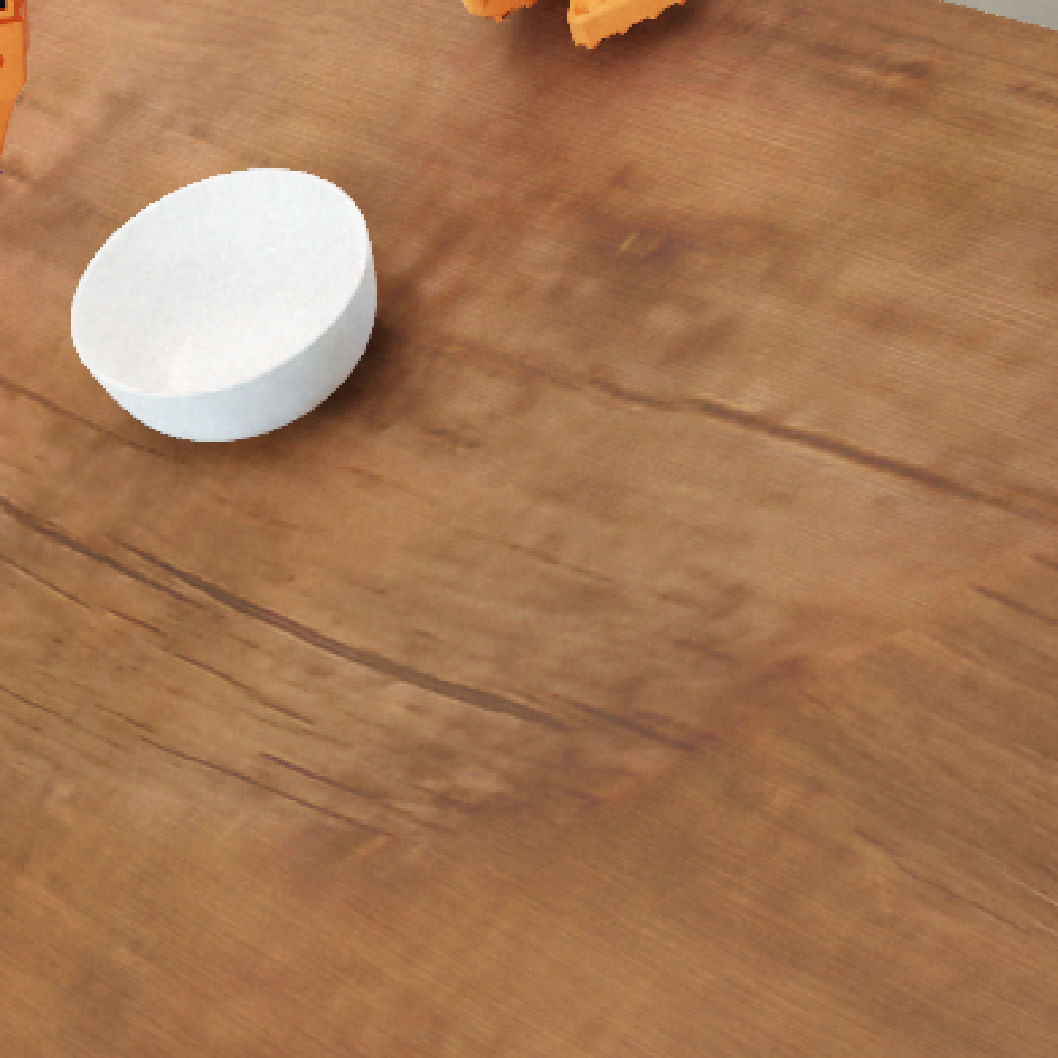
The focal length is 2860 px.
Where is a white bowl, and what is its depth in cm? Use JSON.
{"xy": [280, 256], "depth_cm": 127.9}
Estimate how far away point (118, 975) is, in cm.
105.6
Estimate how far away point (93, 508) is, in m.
1.23
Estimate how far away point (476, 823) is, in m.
1.05
